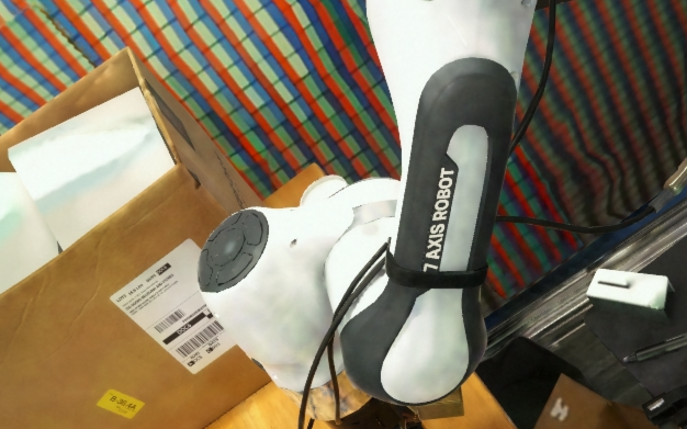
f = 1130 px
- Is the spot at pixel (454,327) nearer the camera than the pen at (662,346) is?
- Yep
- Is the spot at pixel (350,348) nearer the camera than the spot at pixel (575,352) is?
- Yep
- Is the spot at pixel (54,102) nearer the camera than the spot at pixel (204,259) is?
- Nope
